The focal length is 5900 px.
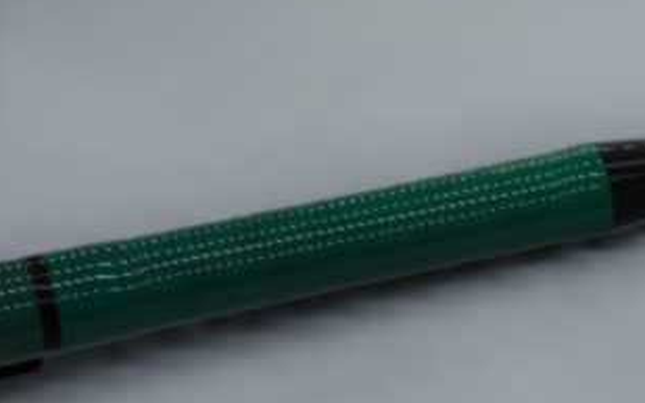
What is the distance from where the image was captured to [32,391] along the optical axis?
658 millimetres

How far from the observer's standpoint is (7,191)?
67.8cm

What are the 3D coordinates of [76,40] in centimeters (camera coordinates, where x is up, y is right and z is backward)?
(1.9, -2.9, -69.2)

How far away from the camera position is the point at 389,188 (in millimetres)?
659

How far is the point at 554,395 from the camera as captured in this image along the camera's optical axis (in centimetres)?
65.1

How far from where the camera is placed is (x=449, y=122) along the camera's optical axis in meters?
0.68

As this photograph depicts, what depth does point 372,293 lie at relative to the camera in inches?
26.11

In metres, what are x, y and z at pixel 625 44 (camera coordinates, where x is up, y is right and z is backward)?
(0.018, 0.035, -0.685)

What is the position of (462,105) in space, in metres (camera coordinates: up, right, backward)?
(0.011, 0.016, -0.681)

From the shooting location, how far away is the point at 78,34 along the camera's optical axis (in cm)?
69.3

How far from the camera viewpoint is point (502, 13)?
69.0 centimetres

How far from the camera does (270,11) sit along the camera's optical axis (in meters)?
0.69
